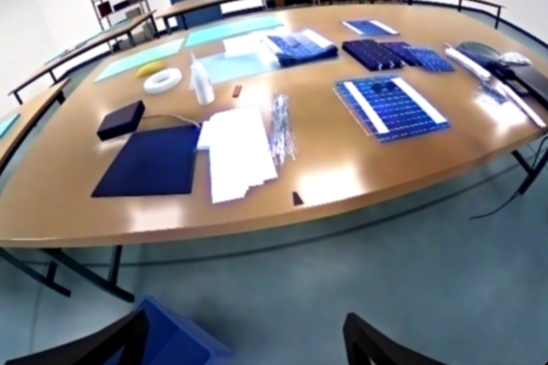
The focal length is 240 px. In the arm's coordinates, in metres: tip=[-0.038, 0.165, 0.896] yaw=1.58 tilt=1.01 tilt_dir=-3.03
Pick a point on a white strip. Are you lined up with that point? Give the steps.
White strip: at (377, 124)
Going straight down, the gripper lands at: (294, 346)
Error right in the image ≈ 0.198 m
Error up in the image ≈ 0.310 m
Image right, in the arm's axes = (cos(yaw), sin(yaw)) = (cos(1.58), sin(1.58)) = (-0.009, 1.000)
Image up, in the arm's axes = (-sin(yaw), cos(yaw)) = (-1.000, -0.009)
Move = error right · image right + error up · image up = 0.198 · (-0.009, 1.000) + 0.310 · (-1.000, -0.009) = (-0.312, 0.195) m
Goal = tip + move = (-0.038, 0.165) + (-0.312, 0.195) = (-0.350, 0.360) m
Length of the move = √((-0.312)² + 0.195²) = 0.368 m
Lined up (within 0.02 m)? 0.368 ≥ 0.02, so no
